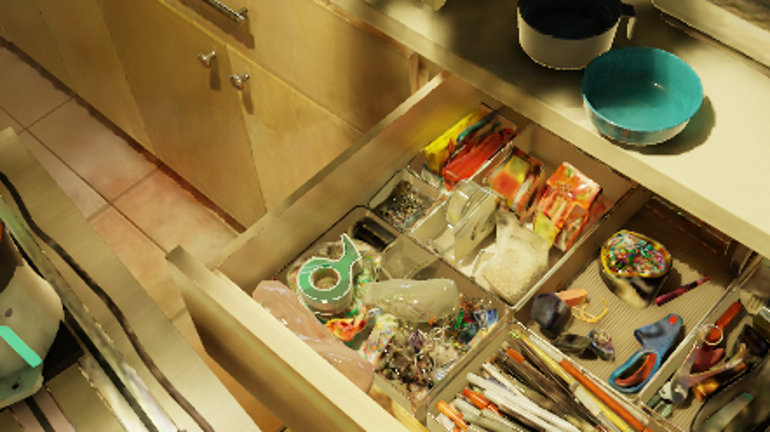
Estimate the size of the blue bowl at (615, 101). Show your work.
Real size ≈ 11.5 cm
Edge pixels: (582, 94), (703, 94)
Size in the image = 703 − 582 = 121 px
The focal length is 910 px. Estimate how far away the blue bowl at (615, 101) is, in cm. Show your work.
Distance from the camera = focal length × real size ÷ size in the image = 910 × 11.5 ÷ 121 = 86.5 cm
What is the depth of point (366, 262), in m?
1.020
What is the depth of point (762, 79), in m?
0.946
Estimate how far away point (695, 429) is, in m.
0.900
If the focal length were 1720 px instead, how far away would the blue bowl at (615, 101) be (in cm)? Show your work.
Distance from the camera = focal length × real size ÷ size in the image = 1720 × 11.5 ÷ 121 = 163.5 cm
